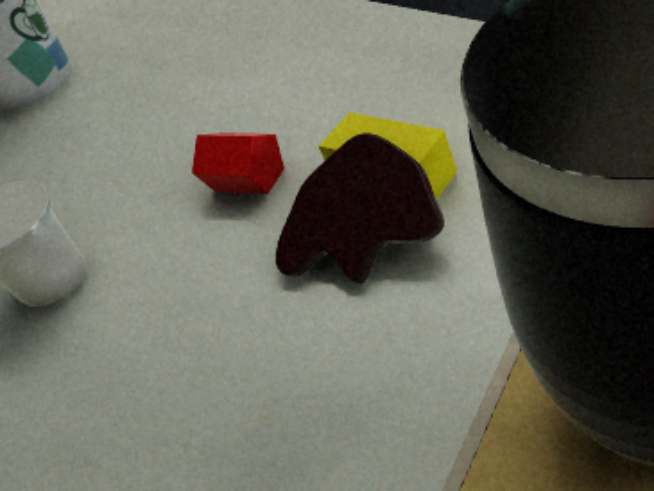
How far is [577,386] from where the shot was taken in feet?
0.535

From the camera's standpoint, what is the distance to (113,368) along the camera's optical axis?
0.396 meters

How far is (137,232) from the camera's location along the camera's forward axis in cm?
46.3

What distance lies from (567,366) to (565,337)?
0.011 m

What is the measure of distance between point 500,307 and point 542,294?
0.190m

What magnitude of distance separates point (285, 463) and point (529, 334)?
17.9cm

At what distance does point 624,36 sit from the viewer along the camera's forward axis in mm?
179

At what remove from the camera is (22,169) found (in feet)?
1.794

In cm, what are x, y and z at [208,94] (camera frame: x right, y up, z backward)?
(-6.8, 9.7, -54.1)

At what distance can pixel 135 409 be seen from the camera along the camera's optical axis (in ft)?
1.226

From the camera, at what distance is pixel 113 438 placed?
36.7 centimetres

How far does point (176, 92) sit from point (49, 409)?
0.238m

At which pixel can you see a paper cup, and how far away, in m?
(8, 38), 0.572 m

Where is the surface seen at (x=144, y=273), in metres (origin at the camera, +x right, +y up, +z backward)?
(-0.085, -0.014, -0.437)

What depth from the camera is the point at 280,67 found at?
21.12 inches
